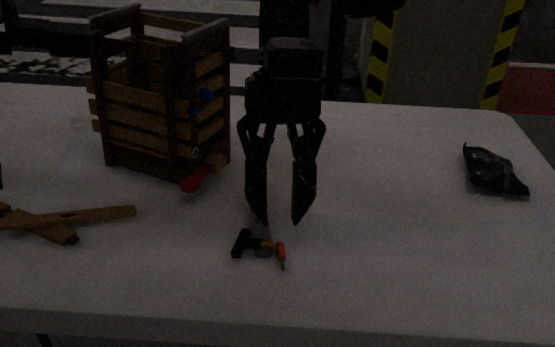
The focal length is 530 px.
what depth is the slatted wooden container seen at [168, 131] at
68.8 cm
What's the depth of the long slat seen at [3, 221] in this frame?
63.7 cm
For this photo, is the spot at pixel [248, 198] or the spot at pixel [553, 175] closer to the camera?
the spot at pixel [248, 198]
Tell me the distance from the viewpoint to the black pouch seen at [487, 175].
77.0 cm
